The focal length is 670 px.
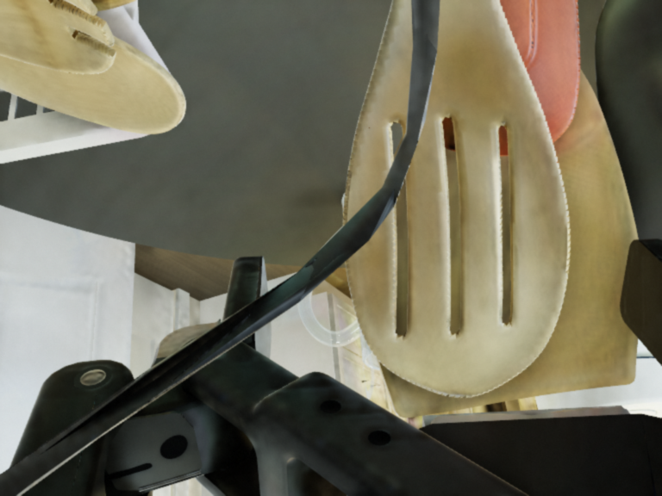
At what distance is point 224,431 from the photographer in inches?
4.49

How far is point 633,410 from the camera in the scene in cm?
48.1

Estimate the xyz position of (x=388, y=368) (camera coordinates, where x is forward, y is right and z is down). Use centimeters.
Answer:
(18.2, 1.6, 3.3)

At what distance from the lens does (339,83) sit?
45.4cm

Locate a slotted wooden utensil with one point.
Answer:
(465, 83)

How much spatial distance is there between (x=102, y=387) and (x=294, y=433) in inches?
1.40

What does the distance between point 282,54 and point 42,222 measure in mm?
1670

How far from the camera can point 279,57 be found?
0.427 metres

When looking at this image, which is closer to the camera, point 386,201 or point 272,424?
point 386,201

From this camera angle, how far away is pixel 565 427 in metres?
0.096

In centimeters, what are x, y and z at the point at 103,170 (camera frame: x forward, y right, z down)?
(52.1, -17.7, -6.0)

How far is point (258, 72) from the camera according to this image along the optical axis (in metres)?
0.438

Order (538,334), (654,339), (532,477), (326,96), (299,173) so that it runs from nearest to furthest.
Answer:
(532,477) < (654,339) < (538,334) < (326,96) < (299,173)

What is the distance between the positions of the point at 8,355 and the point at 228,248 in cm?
130.0

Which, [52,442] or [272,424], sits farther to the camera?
[272,424]

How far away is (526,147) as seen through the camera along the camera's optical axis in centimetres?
17.2

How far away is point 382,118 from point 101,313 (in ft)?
5.976

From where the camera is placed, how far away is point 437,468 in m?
0.080
